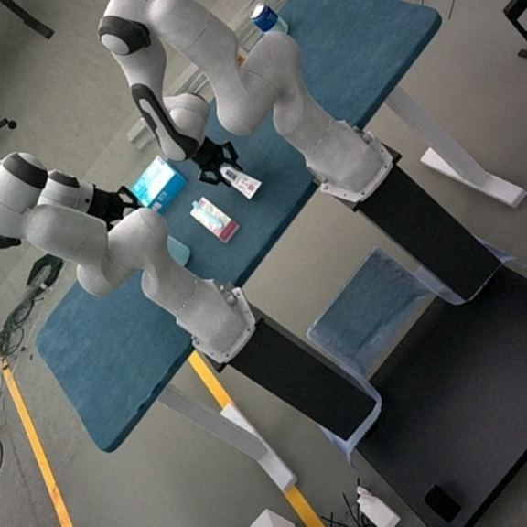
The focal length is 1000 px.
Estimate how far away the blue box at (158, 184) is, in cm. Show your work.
Actual size ≈ 15.0 cm
Opposite edges: (142, 204), (173, 167)
Apparent size = sqrt((173 - 142)^2 + (204 - 167)^2) = 48 px
Distance = focal length * actual size / apparent size = 1000 * 15.0 / 48 = 312.5 cm
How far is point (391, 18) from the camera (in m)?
2.655
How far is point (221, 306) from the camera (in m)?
2.399
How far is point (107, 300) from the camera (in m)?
2.979
